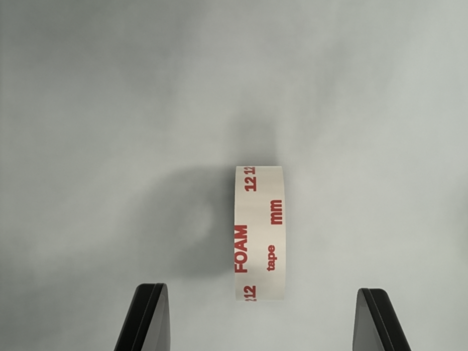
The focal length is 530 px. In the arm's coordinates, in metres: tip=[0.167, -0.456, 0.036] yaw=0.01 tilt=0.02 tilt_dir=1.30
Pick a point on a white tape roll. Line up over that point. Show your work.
White tape roll: pixel (257, 227)
Where the gripper would land: (261, 257)
Gap right in the picture ≈ -0.001 m
Gap up in the picture ≈ 0.009 m
Picture right, in the arm's axes = (cos(yaw), sin(yaw)) = (cos(0.01), sin(0.01)) = (1.000, 0.010)
Picture up, in the arm's axes = (-sin(yaw), cos(yaw)) = (-0.010, 1.000)
Move = gap right × picture right + gap up × picture up = -0.001 × (1.000, 0.010) + 0.009 × (-0.010, 1.000) = (-0.001, 0.009) m
Goal = tip + move = (0.167, -0.456) + (-0.001, 0.009) = (0.166, -0.447) m
Distance to move = √((-0.001)² + 0.009²) = 0.009 m
Already lined up (within 0.02 m)? 0.009 < 0.02, so yes
